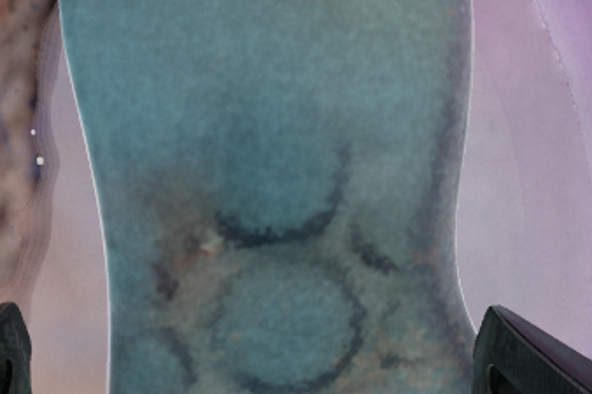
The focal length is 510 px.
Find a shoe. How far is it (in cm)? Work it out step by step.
Location: (296, 197)
Edge pixels: (98, 211), (458, 197)
Size in the image = sqrt((458 - 98)^2 + (211 - 197)^2) = 360 px
True size: about 7.9 cm
Depth = focal length * true size / size in the image = 510 * 7.9 / 360 = 11.2 cm
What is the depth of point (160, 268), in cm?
10.5
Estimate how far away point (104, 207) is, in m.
0.104
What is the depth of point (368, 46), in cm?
10.4
